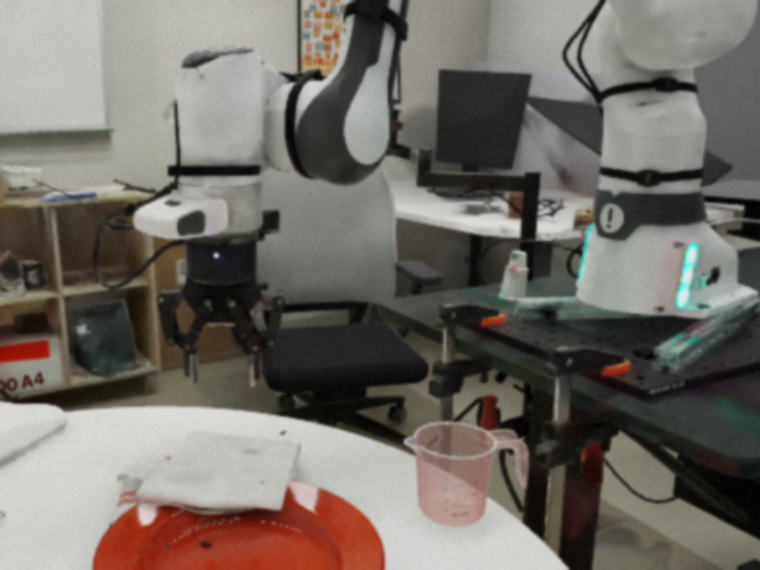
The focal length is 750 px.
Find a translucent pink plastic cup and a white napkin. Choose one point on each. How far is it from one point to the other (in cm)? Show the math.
Translucent pink plastic cup: pixel (467, 472), depth ≈ 73.9 cm
White napkin: pixel (197, 471), depth ≈ 80.2 cm
Difference in the image plane ≈ 27.4 cm
Depth difference = 80.2 - 73.9 = 6.3 cm
Distance = √(difference in the image plane² + depth difference²) = √(27.4² + 6.3²) = 28.1 cm
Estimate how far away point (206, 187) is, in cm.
72.9
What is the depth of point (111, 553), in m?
0.674
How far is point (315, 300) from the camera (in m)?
2.581
